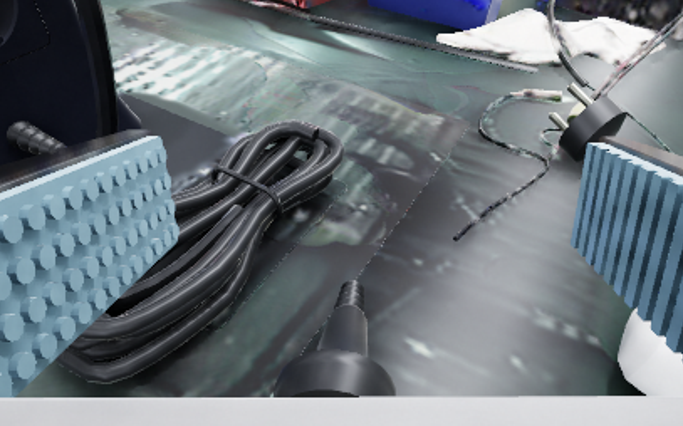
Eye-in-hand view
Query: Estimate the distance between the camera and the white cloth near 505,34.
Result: 33.6 centimeters
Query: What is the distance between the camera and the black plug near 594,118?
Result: 22.3 centimeters
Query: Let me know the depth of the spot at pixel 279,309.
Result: 17.6 centimeters
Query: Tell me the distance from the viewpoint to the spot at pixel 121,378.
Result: 15.0 centimeters
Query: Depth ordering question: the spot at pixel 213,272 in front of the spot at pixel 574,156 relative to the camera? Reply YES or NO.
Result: YES
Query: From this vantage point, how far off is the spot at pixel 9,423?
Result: 2.2 centimeters
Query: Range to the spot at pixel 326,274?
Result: 18.8 centimeters
